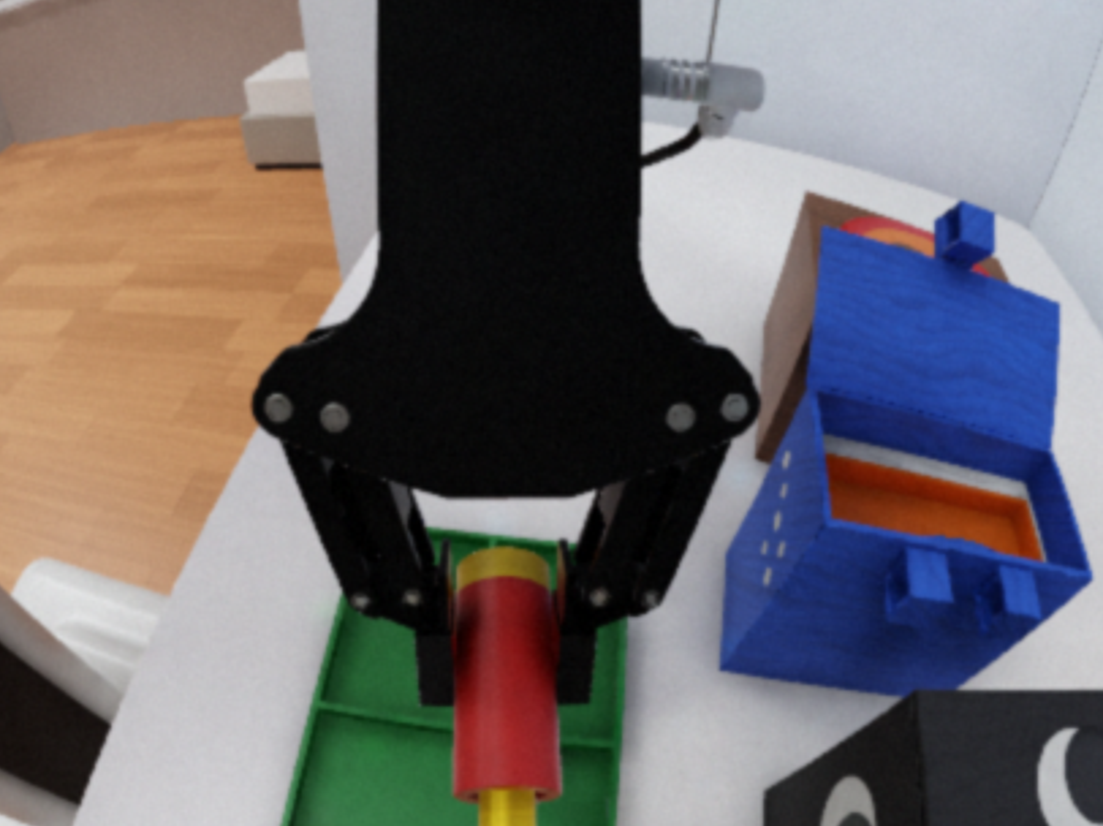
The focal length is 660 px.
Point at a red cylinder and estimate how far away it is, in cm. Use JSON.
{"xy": [517, 753], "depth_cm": 12.4}
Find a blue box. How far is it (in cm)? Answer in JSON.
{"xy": [848, 607], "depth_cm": 18.1}
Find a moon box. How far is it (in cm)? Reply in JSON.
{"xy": [933, 811], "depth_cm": 10.6}
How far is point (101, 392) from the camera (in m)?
1.420
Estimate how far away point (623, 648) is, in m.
0.231
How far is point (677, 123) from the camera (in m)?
0.555
